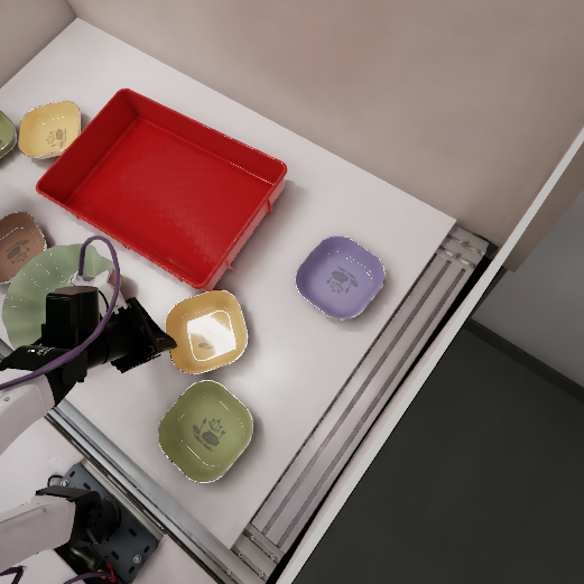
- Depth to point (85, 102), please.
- 1121 mm
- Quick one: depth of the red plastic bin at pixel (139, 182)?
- 1021 mm
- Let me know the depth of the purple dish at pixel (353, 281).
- 888 mm
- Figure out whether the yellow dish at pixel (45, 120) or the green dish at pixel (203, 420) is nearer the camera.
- the green dish
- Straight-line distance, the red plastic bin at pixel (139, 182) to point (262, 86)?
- 330 mm
